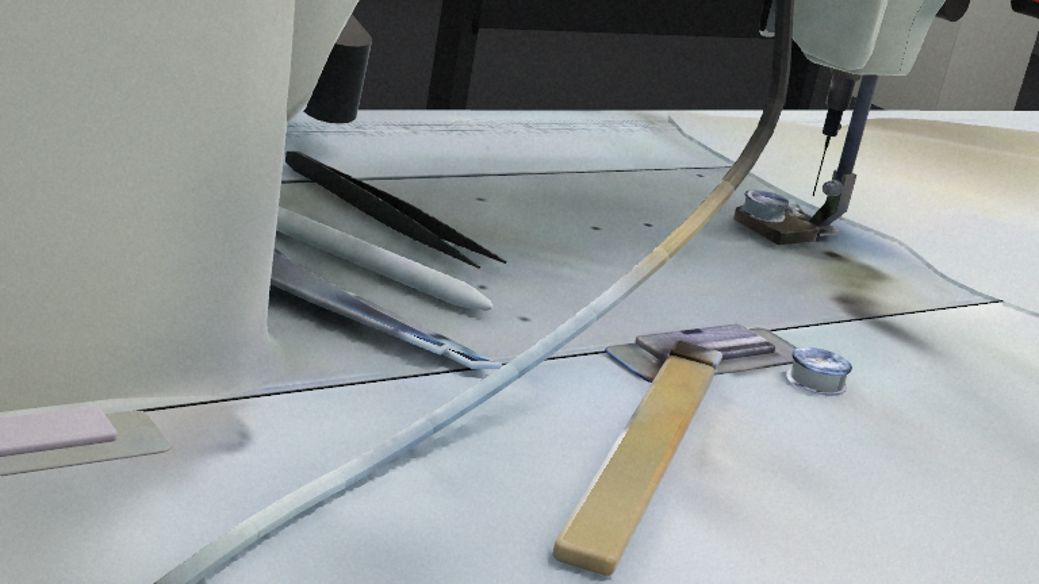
What does the metal bobbin at pixel [806, 369] measure across? Roughly is fine.
2 cm
Given the metal bobbin at pixel [806, 369] and the tan cleaning brush, return the one closer to the camera.
1: the tan cleaning brush
2: the metal bobbin
1
Which is closest to the camera between the large scissors and the dark tweezers?
1: the large scissors
2: the dark tweezers
1
Which sits further from the lens, the white marking pen or the brown seam guide?
1: the white marking pen
2: the brown seam guide
2
